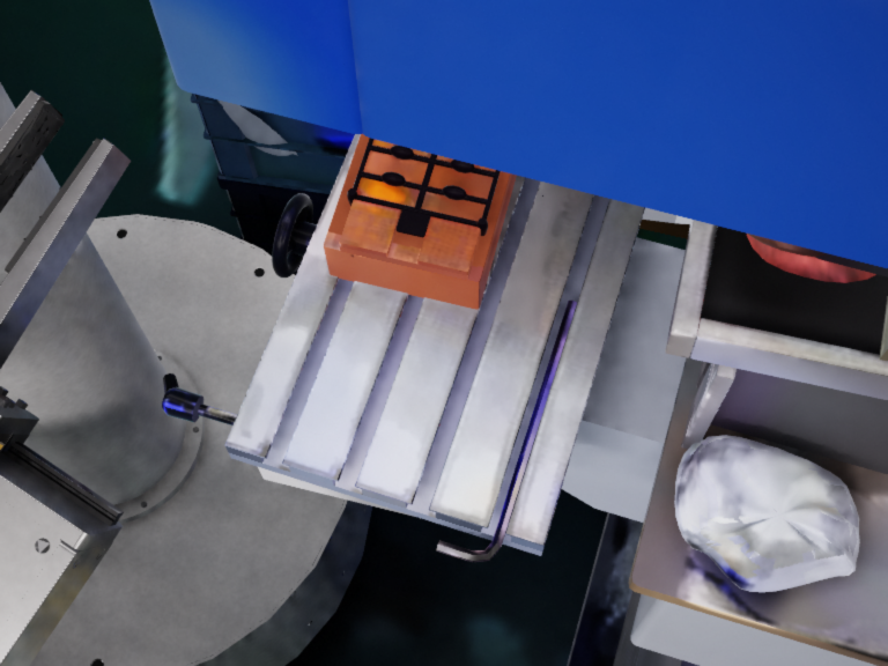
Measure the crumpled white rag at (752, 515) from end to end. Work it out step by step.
Physical span ~ 8.5 cm
Edges: (674, 501), (858, 535)
Apparent span = sqrt((858 - 674)**2 + (535 - 501)**2) = 187 px
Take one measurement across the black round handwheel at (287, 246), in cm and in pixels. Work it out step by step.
Physical span ~ 4.4 cm
Edges: (276, 274), (308, 197)
Apparent span = sqrt((308 - 276)**2 + (274 - 197)**2) = 83 px
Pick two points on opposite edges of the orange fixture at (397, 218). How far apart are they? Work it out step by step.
Physical span ~ 7.5 cm
Edges: (337, 202), (497, 245)
Apparent span = sqrt((497 - 337)**2 + (245 - 202)**2) = 166 px
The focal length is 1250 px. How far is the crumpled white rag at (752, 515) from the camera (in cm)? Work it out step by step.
Distance = focal length * physical span / apparent span = 1250 * 8.5 / 187 = 56.8 cm
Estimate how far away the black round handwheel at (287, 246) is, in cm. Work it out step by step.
Distance = focal length * physical span / apparent span = 1250 * 4.4 / 83 = 66.3 cm
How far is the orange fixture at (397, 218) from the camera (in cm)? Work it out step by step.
Distance = focal length * physical span / apparent span = 1250 * 7.5 / 166 = 56.5 cm
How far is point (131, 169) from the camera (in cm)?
172.6
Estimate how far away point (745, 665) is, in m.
0.724
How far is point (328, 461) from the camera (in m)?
0.547
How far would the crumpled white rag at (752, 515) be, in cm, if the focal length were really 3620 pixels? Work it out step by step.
Distance = focal length * physical span / apparent span = 3620 * 8.5 / 187 = 164.5 cm
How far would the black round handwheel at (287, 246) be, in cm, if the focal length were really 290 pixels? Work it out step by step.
Distance = focal length * physical span / apparent span = 290 * 4.4 / 83 = 15.4 cm
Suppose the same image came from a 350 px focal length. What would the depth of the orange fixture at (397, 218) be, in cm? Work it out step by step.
Distance = focal length * physical span / apparent span = 350 * 7.5 / 166 = 15.8 cm
